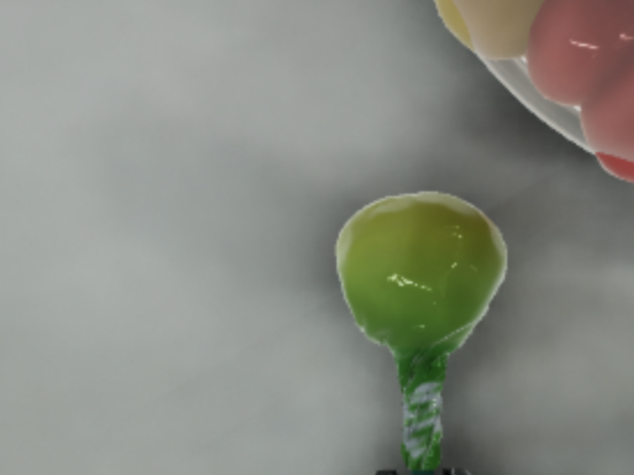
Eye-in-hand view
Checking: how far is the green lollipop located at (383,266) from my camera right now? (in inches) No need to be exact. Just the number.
3
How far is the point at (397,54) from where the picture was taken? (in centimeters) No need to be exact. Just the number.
12
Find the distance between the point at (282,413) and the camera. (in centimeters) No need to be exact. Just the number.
10
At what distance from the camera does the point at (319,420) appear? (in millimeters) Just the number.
100
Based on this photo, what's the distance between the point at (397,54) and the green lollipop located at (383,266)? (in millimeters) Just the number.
59
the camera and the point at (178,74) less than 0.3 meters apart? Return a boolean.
True
